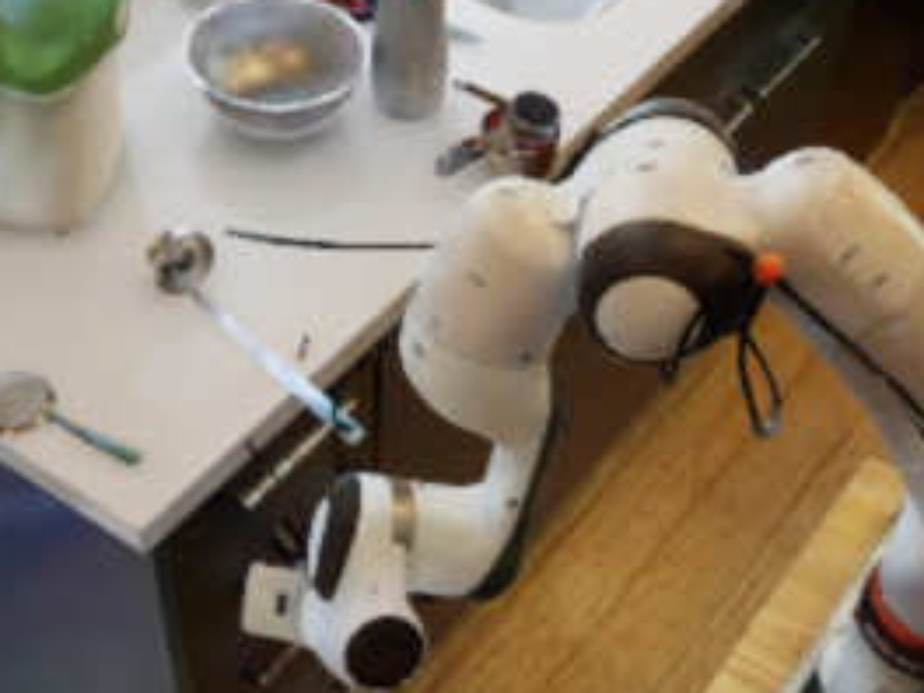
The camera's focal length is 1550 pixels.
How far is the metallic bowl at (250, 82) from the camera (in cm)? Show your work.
Real span ~ 19.6 cm
Edge pixels: (182, 64), (367, 64)
Span in pixels = 367 - 182 = 185 px
Depth = focal length * real span / span in pixels = 1550 * 19.6 / 185 = 164.2 cm
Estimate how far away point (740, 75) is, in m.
2.12
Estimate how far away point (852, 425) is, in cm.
272.2
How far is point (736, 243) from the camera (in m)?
0.99
